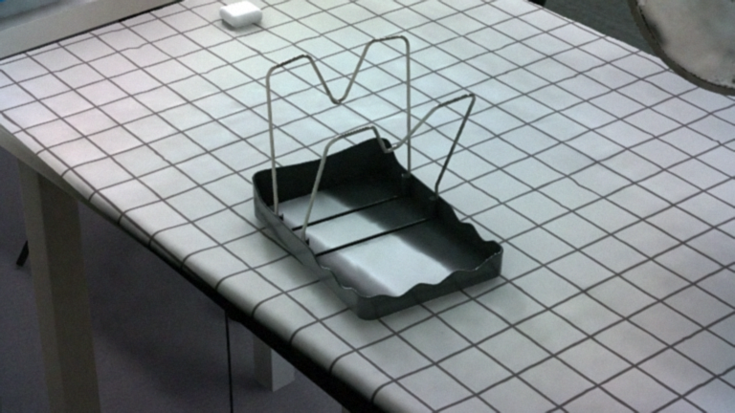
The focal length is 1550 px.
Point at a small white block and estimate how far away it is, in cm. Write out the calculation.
Location: (239, 10)
Endpoints: (222, 19), (259, 9)
Apparent span = √((259 - 222)² + (19 - 9)²) = 38 px
Physical span ≈ 4.2 cm
Distance = focal length × physical span / apparent span = 1550 × 4.2 / 38 = 171.3 cm
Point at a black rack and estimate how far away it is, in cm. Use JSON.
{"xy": [375, 211], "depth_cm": 135.5}
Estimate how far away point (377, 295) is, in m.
1.208
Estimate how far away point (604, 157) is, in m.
1.444
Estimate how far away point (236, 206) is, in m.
1.367
